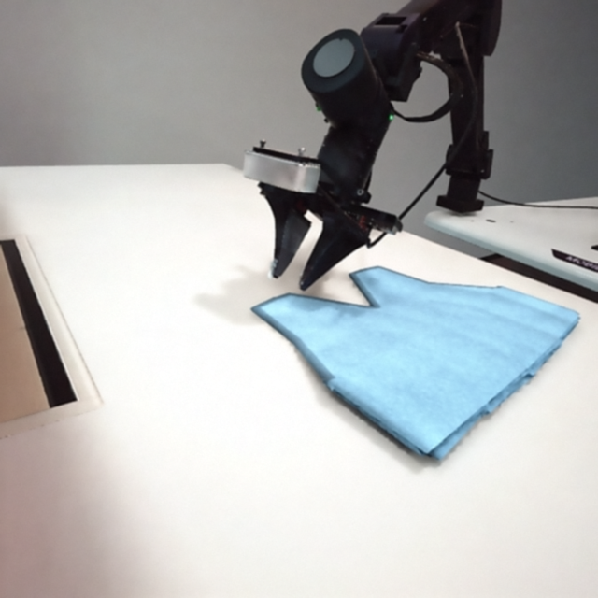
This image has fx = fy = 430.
Depth to the spot at x=181, y=427, please. Report lengths in m.
0.278 meters.

distance camera the sleeveless shirt at x=432, y=388
Report lengths in m.
0.310 meters.

What depth would a depth sensor at the camera report for the spot at x=365, y=60 in m?
0.360 meters.

Which is further into the scene, the spot at x=190, y=209 or the spot at x=63, y=571?
The spot at x=190, y=209.

distance from the spot at x=190, y=209 to the sleeveless shirt at x=432, y=388 in m?
0.573 meters.

How far is the spot at x=357, y=198 to the spot at x=365, y=60 in m?
0.119 meters.

how far between the spot at x=519, y=454 and the spot at x=63, y=571
Report lengths in m.
0.266 meters.

What's the camera depth reading for the spot at x=357, y=198 in m?
0.424 meters.

